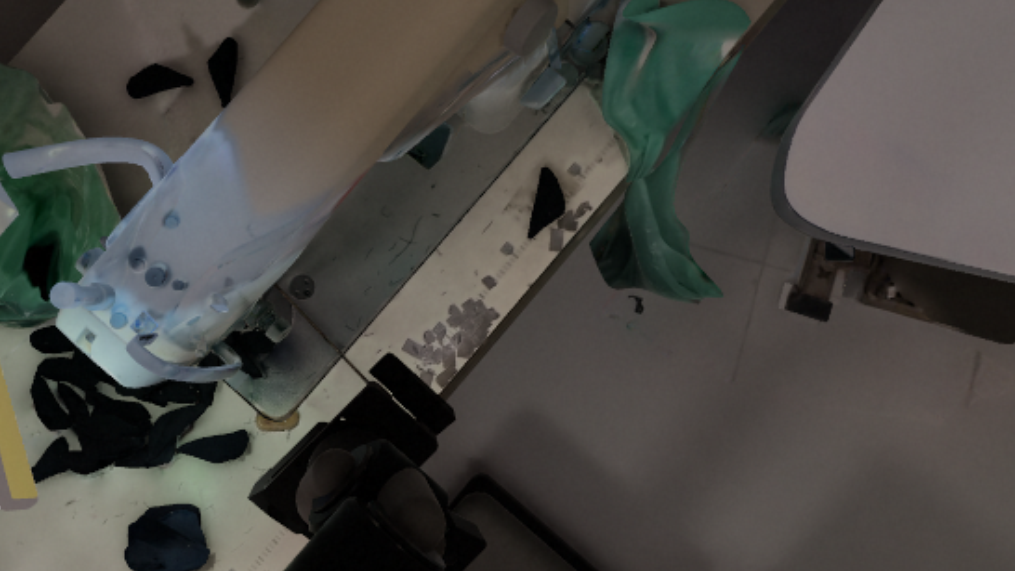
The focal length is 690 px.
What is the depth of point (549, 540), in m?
1.25
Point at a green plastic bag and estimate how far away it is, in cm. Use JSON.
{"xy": [647, 80], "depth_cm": 64.3}
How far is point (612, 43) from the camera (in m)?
0.65
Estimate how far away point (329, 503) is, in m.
0.34
